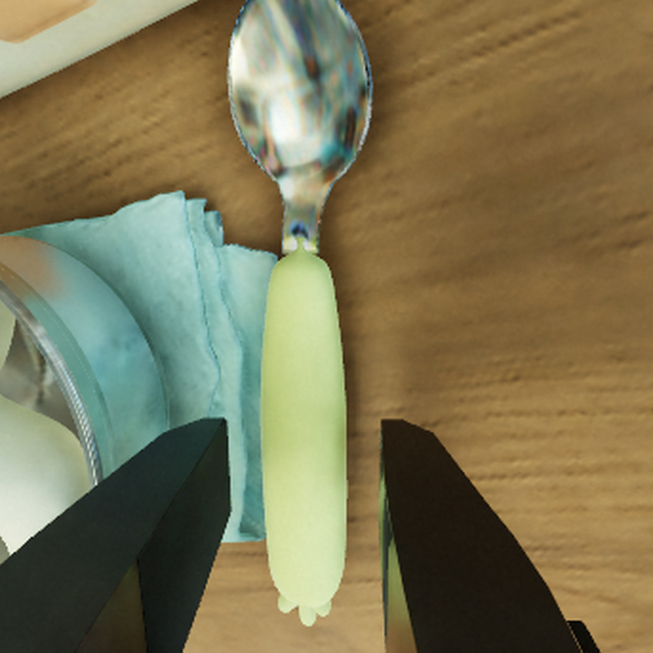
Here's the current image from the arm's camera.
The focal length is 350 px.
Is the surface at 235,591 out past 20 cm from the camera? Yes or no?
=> No.
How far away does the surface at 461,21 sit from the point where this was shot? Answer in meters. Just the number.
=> 0.060
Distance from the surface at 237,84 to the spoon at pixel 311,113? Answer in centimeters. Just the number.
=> 1.6
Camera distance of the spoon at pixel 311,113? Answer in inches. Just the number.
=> 2.6
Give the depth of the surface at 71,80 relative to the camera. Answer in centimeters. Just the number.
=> 8.5
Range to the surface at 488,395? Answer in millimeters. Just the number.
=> 90
